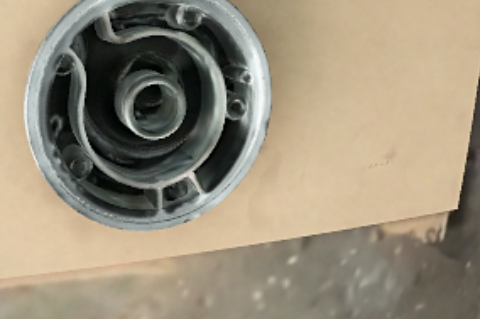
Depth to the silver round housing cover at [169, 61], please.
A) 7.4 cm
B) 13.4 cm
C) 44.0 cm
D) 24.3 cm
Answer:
D
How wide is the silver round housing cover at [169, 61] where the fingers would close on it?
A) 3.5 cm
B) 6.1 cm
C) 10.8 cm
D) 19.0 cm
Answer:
C
